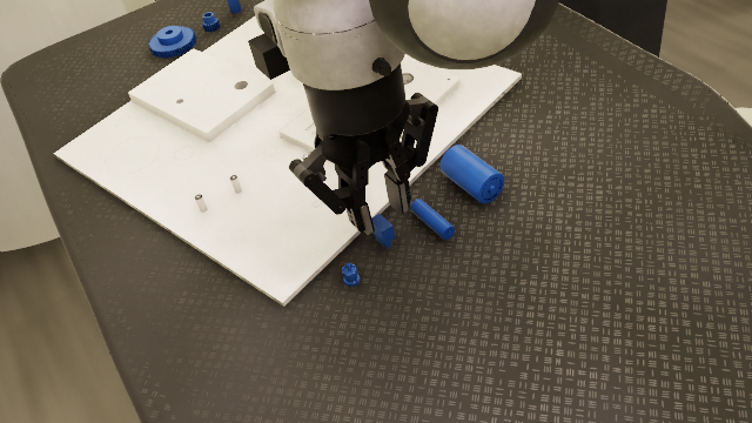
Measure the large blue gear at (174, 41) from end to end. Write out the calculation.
Physical size ≈ 6.5 cm
Edges: (149, 41), (196, 41)
Size in pixels = 196 − 149 = 47 px
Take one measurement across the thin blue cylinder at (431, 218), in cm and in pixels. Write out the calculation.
Physical size ≈ 5.2 cm
Edges: (412, 202), (452, 236)
Size in pixels = √((452 − 412)² + (236 − 202)²) = 52 px
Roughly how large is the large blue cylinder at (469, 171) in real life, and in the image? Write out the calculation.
Physical size ≈ 6.5 cm
Edges: (445, 154), (499, 194)
Size in pixels = √((499 − 445)² + (194 − 154)²) = 67 px
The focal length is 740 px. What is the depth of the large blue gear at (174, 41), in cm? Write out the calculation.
Distance from the camera = focal length × physical size ÷ size in pixels = 740 × 6.5 ÷ 47 = 102.3 cm
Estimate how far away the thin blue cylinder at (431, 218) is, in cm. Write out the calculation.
Distance from the camera = focal length × physical size ÷ size in pixels = 740 × 5.2 ÷ 52 = 74.0 cm
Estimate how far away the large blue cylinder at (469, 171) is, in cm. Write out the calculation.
Distance from the camera = focal length × physical size ÷ size in pixels = 740 × 6.5 ÷ 67 = 71.8 cm
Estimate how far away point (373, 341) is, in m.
0.62
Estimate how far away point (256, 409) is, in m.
0.59
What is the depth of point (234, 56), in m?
0.94
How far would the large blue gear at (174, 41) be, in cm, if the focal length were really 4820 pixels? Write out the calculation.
Distance from the camera = focal length × physical size ÷ size in pixels = 4820 × 6.5 ÷ 47 = 666.6 cm
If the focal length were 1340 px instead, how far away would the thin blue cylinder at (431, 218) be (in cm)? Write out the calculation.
Distance from the camera = focal length × physical size ÷ size in pixels = 1340 × 5.2 ÷ 52 = 134.0 cm
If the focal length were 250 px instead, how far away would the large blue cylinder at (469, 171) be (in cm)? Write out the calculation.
Distance from the camera = focal length × physical size ÷ size in pixels = 250 × 6.5 ÷ 67 = 24.3 cm
